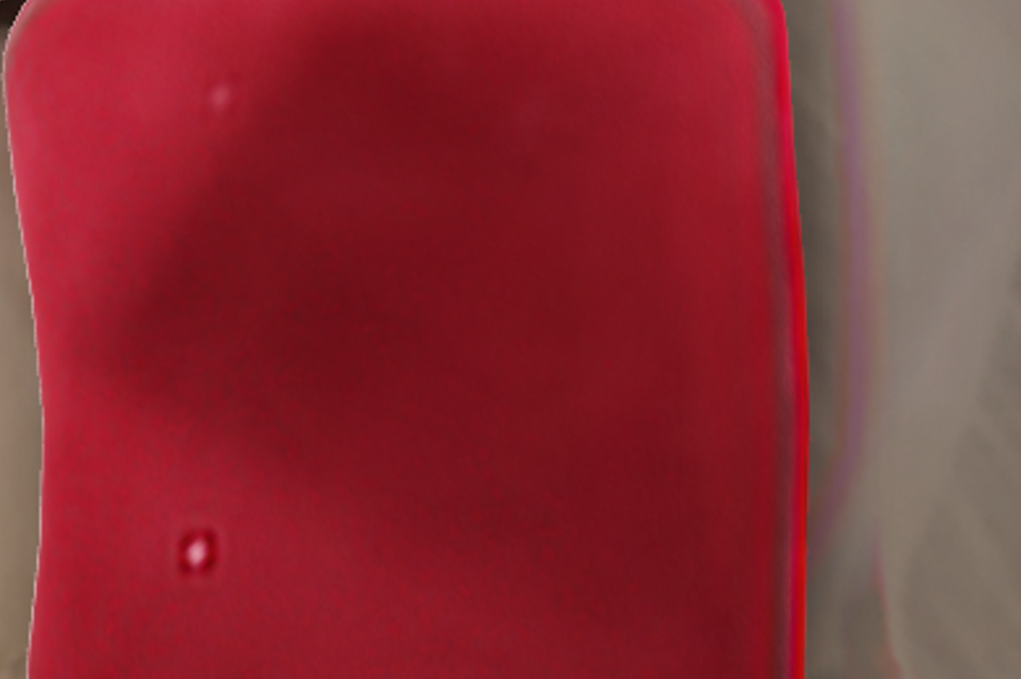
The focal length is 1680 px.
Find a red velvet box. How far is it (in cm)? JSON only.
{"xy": [523, 453], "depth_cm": 10.6}
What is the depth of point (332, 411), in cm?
10.6
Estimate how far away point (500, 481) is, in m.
0.105
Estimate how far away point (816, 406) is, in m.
0.138
